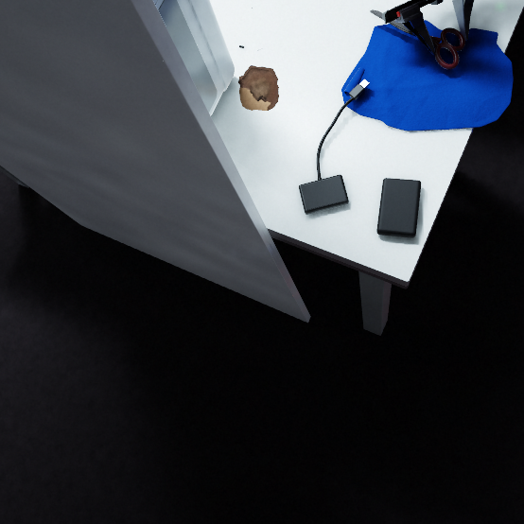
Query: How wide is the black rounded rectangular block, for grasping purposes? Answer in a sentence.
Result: The width across the black rounded rectangular block works out to 5.9 centimeters.
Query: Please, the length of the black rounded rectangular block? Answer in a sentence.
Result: The true length of the black rounded rectangular block, not its pixel size, is 9.4 centimeters.
